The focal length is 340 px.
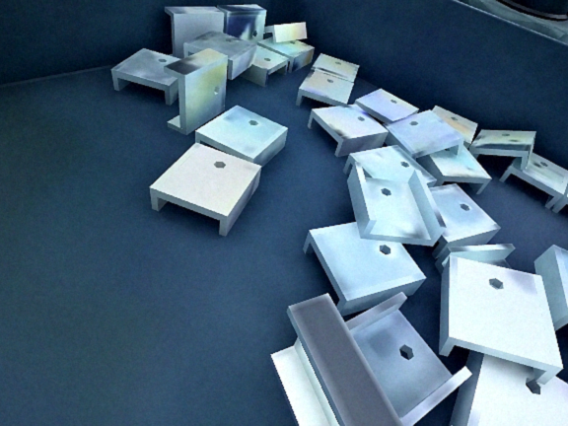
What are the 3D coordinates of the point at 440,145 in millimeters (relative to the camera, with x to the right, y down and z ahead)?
(40, -17, 86)

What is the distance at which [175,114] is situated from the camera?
9.1cm

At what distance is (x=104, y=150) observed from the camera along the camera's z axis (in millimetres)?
76

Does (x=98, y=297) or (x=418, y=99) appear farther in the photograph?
(x=418, y=99)

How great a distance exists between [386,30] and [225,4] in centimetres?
5.6

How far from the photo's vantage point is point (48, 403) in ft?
0.14

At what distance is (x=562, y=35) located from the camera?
1.066 feet

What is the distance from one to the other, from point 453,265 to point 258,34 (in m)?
0.10

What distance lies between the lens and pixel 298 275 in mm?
62

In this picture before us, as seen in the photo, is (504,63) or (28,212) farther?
(504,63)

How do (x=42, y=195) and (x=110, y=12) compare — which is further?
(x=110, y=12)

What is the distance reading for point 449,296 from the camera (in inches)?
2.13

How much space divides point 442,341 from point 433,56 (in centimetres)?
9.7

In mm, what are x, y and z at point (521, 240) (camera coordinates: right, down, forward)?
(58, 7, 80)

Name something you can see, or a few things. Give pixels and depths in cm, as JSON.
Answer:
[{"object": "metal bracket", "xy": [207, 99], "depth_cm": 8.6}]

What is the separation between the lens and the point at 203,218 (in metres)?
0.07

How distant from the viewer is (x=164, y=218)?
66 millimetres

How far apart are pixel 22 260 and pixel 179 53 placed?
0.08 meters
